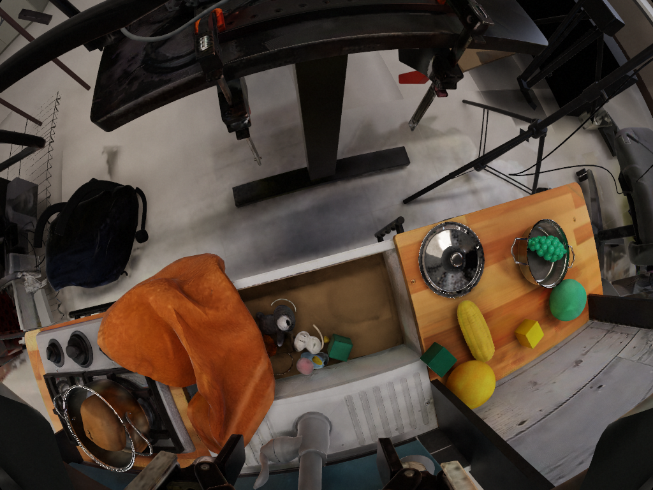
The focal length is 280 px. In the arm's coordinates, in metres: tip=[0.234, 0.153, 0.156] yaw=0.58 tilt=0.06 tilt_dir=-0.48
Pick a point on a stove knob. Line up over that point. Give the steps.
Stove knob: at (81, 355)
Spot straight below the gripper: (315, 349)
Gap right in the picture ~ -0.353 m
Gap up in the picture ~ -0.027 m
Picture right, in the arm's axes = (cos(yaw), sin(yaw)) = (cos(0.58), sin(0.58)) = (0.836, 0.548)
Picture up, in the arm's axes = (-sin(yaw), cos(yaw)) = (-0.548, 0.836)
Move = gap right * picture right + gap up * picture up = -0.353 * (0.836, 0.548) + (-0.027) * (-0.548, 0.836) = (-0.280, -0.216) m
Target = tip + move = (0.234, 0.153) + (-0.280, -0.216) = (-0.046, -0.063) m
Length of the move = sqrt((-0.280)**2 + (-0.216)**2) = 0.354 m
Lined up before the move (within 0.02 m)? 0.354 >= 0.02, so no
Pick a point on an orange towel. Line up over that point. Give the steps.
Orange towel: at (198, 332)
Spot straight below the gripper: (315, 349)
Gap right in the picture ~ -0.141 m
Gap up in the picture ~ 0.034 m
Picture right, in the arm's axes = (cos(yaw), sin(yaw)) = (cos(0.58), sin(0.58)) = (0.836, 0.548)
Picture up, in the arm's axes = (-sin(yaw), cos(yaw)) = (-0.548, 0.836)
Move = gap right * picture right + gap up * picture up = -0.141 * (0.836, 0.548) + 0.034 * (-0.548, 0.836) = (-0.137, -0.049) m
Target = tip + move = (0.234, 0.153) + (-0.137, -0.049) = (0.097, 0.104) m
Length of the move = sqrt((-0.137)**2 + (-0.049)**2) = 0.145 m
Lined up before the move (within 0.02 m)? 0.145 >= 0.02, so no
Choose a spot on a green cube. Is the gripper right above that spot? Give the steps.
Green cube: at (438, 357)
Spot straight below the gripper: (315, 349)
Gap right in the picture ~ 0.146 m
Gap up in the picture ~ 0.006 m, after correcting for the viewing angle (in raw pixels, the point is below the landing spot)
Picture right, in the arm's axes = (cos(yaw), sin(yaw)) = (cos(0.58), sin(0.58)) = (0.836, 0.548)
Picture up, in the arm's axes = (-sin(yaw), cos(yaw)) = (-0.548, 0.836)
Move = gap right * picture right + gap up * picture up = 0.146 * (0.836, 0.548) + 0.006 * (-0.548, 0.836) = (0.119, 0.085) m
Target = tip + move = (0.234, 0.153) + (0.119, 0.085) = (0.353, 0.238) m
Length of the move = sqrt(0.119**2 + 0.085**2) = 0.146 m
Lined up (within 0.02 m)? 0.146 >= 0.02, so no
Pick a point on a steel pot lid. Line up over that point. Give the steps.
Steel pot lid: at (442, 254)
Spot straight below the gripper: (315, 349)
Gap right in the picture ~ 0.160 m
Gap up in the picture ~ 0.131 m
Picture right, in the arm's axes = (cos(yaw), sin(yaw)) = (cos(0.58), sin(0.58)) = (0.836, 0.548)
Picture up, in the arm's axes = (-sin(yaw), cos(yaw)) = (-0.548, 0.836)
Move = gap right * picture right + gap up * picture up = 0.160 * (0.836, 0.548) + 0.131 * (-0.548, 0.836) = (0.062, 0.197) m
Target = tip + move = (0.234, 0.153) + (0.062, 0.197) = (0.296, 0.350) m
Length of the move = sqrt(0.062**2 + 0.197**2) = 0.207 m
Lined up before the move (within 0.02 m)? 0.207 >= 0.02, so no
